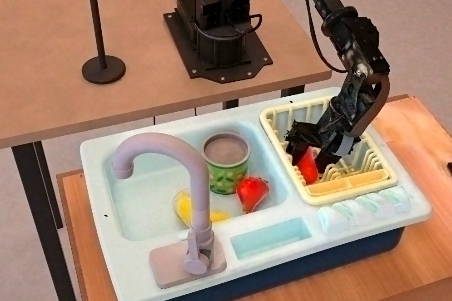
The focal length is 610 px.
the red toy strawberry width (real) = 3.7 cm
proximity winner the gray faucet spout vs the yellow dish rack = The gray faucet spout
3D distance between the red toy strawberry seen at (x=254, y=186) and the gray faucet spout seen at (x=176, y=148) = 24.8 cm
